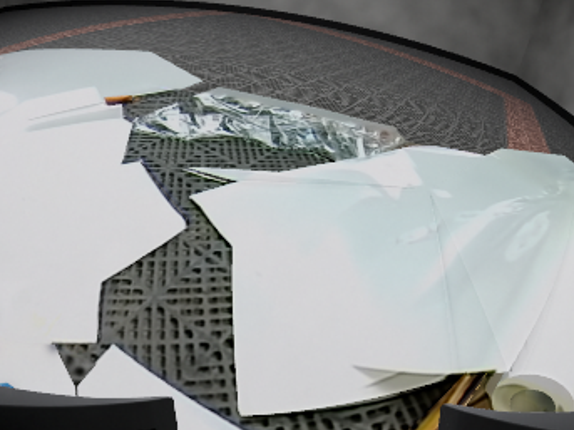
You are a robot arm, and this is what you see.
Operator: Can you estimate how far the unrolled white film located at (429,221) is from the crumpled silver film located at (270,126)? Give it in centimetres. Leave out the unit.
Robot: 85.3
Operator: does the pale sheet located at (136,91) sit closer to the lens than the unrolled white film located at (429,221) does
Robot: no
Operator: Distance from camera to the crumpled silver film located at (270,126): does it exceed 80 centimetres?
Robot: yes
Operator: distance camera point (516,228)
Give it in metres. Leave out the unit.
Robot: 0.797
